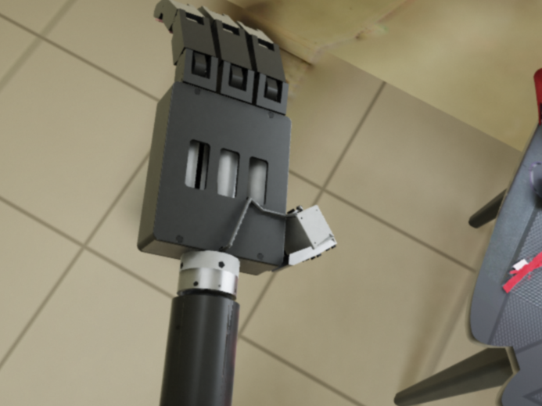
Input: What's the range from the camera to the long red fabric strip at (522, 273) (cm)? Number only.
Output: 106.2
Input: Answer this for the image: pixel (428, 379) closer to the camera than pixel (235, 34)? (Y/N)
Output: N.
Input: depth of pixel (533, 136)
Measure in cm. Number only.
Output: 115.5
